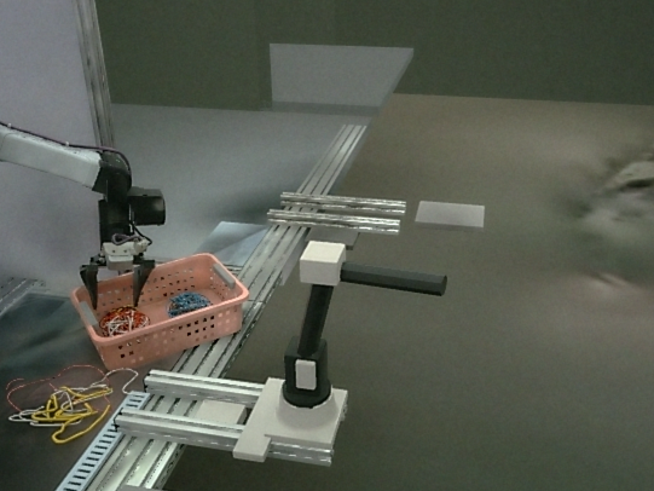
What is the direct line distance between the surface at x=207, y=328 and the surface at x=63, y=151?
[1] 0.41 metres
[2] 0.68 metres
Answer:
[1]
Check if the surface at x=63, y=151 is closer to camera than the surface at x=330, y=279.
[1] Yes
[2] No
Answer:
[2]
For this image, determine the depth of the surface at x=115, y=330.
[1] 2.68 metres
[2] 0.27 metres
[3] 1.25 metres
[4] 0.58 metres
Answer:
[3]
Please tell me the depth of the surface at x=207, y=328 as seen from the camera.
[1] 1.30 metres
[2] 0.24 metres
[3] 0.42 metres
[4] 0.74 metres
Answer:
[1]
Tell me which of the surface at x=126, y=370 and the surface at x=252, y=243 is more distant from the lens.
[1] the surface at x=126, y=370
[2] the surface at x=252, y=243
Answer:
[2]
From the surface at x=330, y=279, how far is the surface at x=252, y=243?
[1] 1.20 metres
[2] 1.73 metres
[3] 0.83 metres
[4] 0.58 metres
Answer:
[3]
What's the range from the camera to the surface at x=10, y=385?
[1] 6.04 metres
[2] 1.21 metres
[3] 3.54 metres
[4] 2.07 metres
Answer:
[2]
